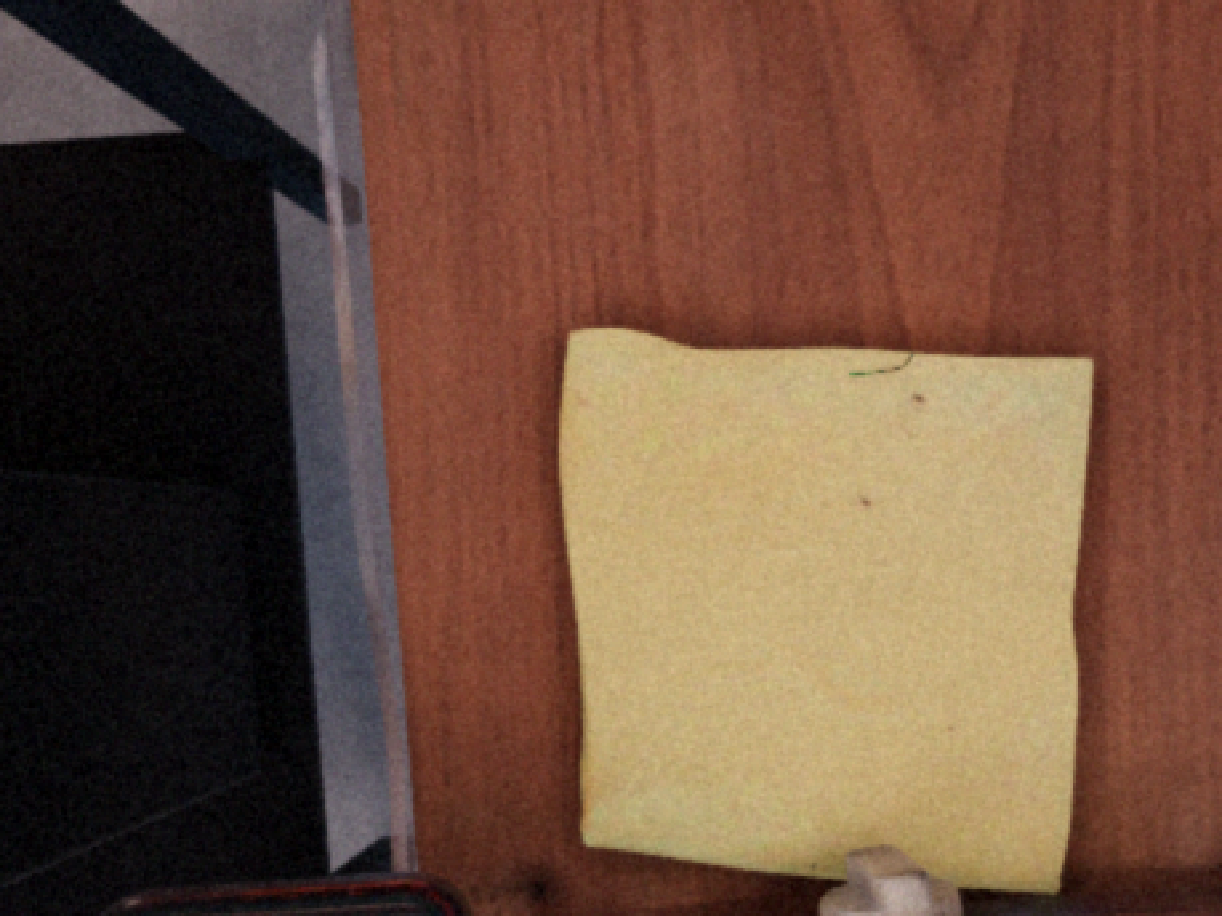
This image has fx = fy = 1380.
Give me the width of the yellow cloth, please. It measures about 97 mm.
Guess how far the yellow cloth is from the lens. 268 mm from the camera.
